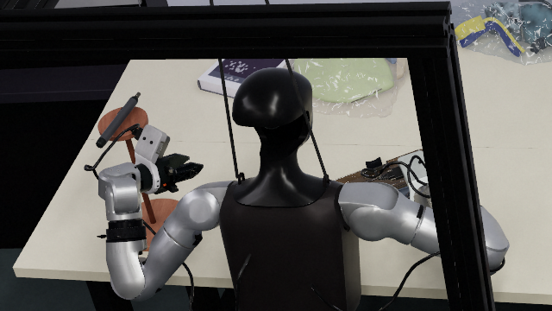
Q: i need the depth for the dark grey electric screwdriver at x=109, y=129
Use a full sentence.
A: The estimated depth of the dark grey electric screwdriver at x=109, y=129 from the camera is 2.85m.
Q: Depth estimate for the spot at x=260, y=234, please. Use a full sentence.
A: Relative to the camera, the spot at x=260, y=234 sits at a depth of 2.53m.
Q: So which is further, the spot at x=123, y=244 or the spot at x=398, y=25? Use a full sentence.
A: When the spot at x=123, y=244 and the spot at x=398, y=25 are compared by camera distance, the farther is the spot at x=123, y=244.
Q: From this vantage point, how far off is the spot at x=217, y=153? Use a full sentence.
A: Measured from the camera, the spot at x=217, y=153 is 3.19m away.
